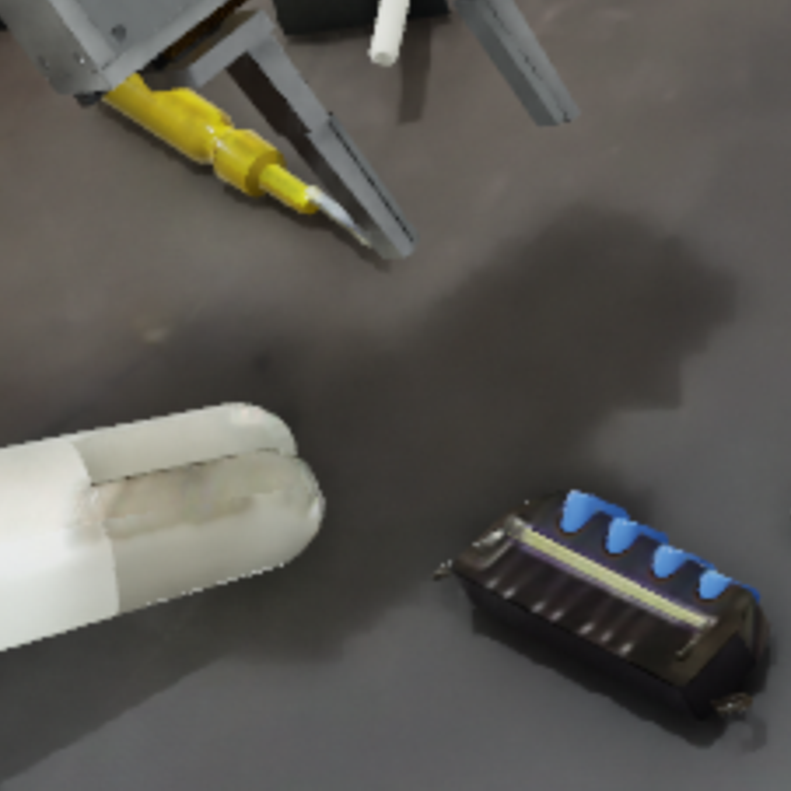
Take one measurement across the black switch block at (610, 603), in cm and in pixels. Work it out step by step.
Actual size ≈ 4.0 cm
Edges: (581, 660), (649, 528)
Size in the image = √((649 − 581)² + (660 − 528)²) = 148 px
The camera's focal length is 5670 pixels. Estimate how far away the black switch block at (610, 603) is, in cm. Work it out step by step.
Distance = focal length × actual size / size in the image = 5670 × 4.0 / 148 = 153.2 cm
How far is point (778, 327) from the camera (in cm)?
158.3
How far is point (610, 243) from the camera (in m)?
1.621
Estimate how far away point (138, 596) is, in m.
1.525
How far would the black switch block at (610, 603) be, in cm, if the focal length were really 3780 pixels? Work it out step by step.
Distance = focal length × actual size / size in the image = 3780 × 4.0 / 148 = 102.2 cm
